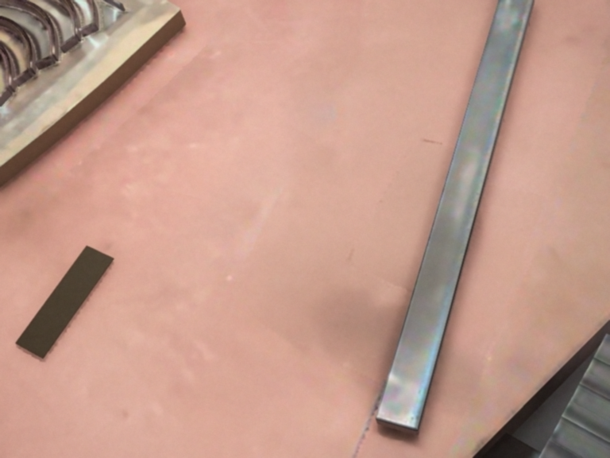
Estimate the distance from the camera to the flat steel bar near (455,223). In centimeters, please. A rough figure will do. Answer: Approx. 40 cm.
Estimate the distance from the camera to the spot at pixel (609,401). In centimeters, please. A rough figure will do. Answer: Approx. 29 cm.
Estimate the distance from the camera to the spot at pixel (14,168). In centimeters, please. A rough figure will do. Answer: Approx. 46 cm.
Estimate the distance from the camera to the spot at pixel (505,52). In centimeters, please. A rough figure will do. Answer: Approx. 45 cm.
